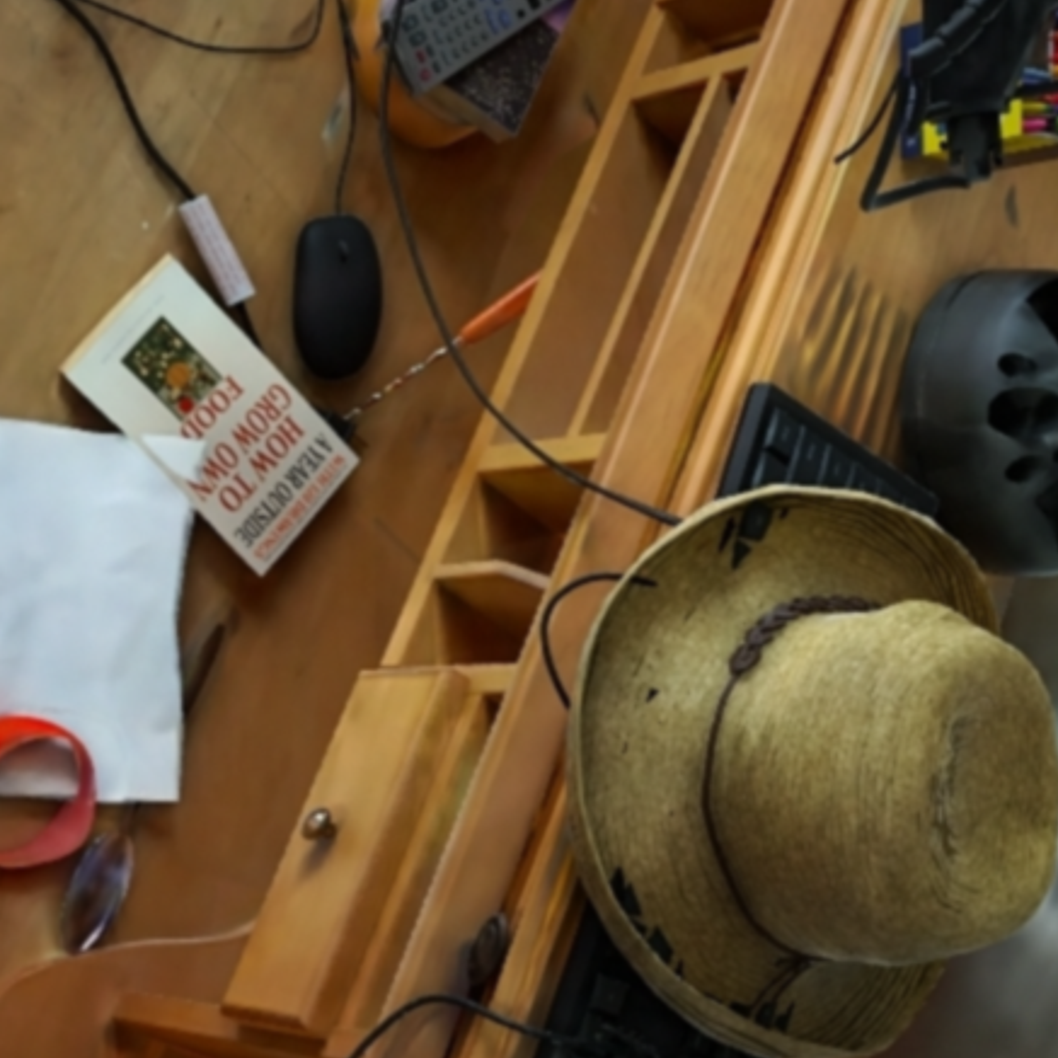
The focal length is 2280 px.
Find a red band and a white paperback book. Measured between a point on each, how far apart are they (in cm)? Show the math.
Red band: pixel (71, 829), depth ≈ 132.0 cm
White paperback book: pixel (163, 378), depth ≈ 136.4 cm
Gap in the image plane ≈ 27.0 cm
Depth gap = 136.4 - 132.0 = 4.4 cm
Straight-line distance = √(gap in the image plane² + depth gap²) = √(27.0² + 4.4²) = 27.4 cm
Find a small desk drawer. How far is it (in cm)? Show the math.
Position in the image: (299, 955)
Edges: (271, 1030), (416, 668)
Apparent size = √((416 - 271)² + (1030 - 668)²) = 390 px
Real size ≈ 21.0 cm
Distance from the camera = focal length · real size / apparent size = 2280 · 21.0 / 390 = 122.8 cm
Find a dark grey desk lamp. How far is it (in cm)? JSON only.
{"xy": [1018, 422], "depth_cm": 119.5}
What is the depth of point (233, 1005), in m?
1.215
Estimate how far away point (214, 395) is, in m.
1.385
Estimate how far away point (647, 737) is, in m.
1.048
